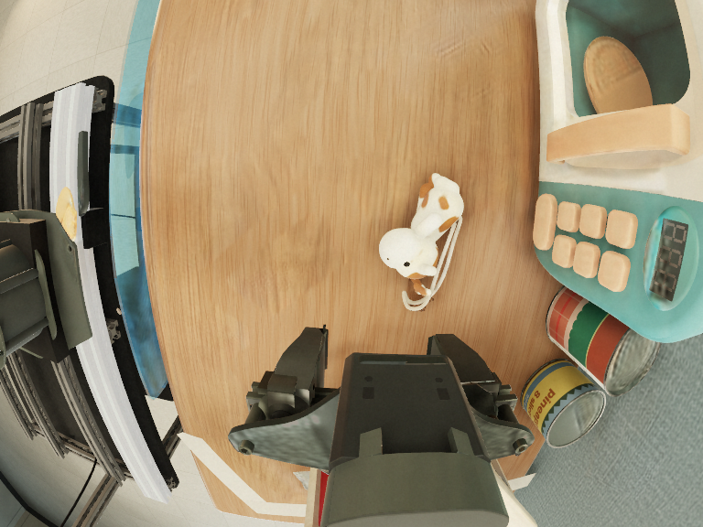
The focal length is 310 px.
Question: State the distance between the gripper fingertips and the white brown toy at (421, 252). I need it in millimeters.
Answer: 62 millimeters

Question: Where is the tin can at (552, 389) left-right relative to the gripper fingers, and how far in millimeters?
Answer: right 151 millimeters

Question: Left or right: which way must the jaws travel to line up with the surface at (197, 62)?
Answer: left

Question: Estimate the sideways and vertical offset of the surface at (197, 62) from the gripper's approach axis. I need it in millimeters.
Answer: left 118 millimeters, up 166 millimeters

